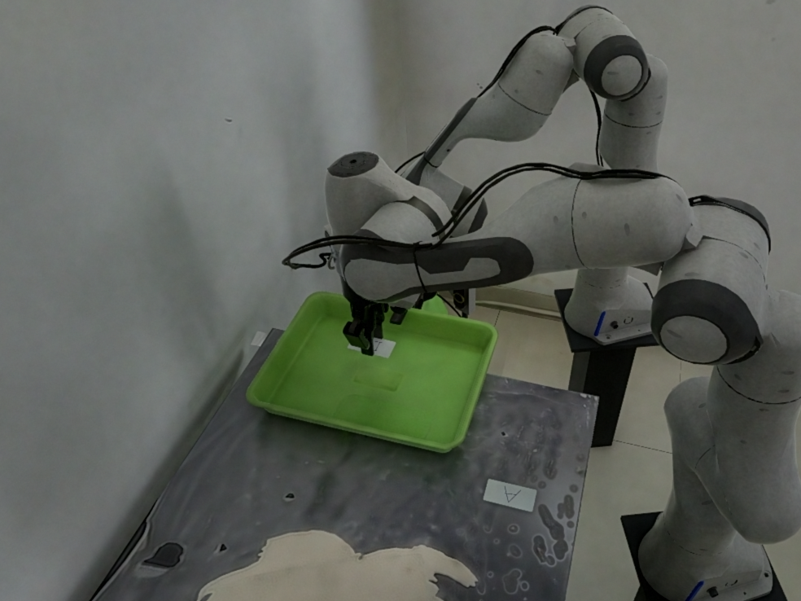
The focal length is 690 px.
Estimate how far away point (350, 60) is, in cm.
149.3
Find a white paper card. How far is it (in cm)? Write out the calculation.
Pixel: (520, 494)
Endpoints: (485, 489), (534, 501)
Span in the image = √((534 − 485)² + (501 − 489)²) = 50 px
Physical span ≈ 7.4 cm
Distance from the camera = focal length × physical span / span in the image = 690 × 7.4 / 50 = 102.1 cm
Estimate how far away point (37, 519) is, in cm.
84.4
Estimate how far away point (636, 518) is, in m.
1.266
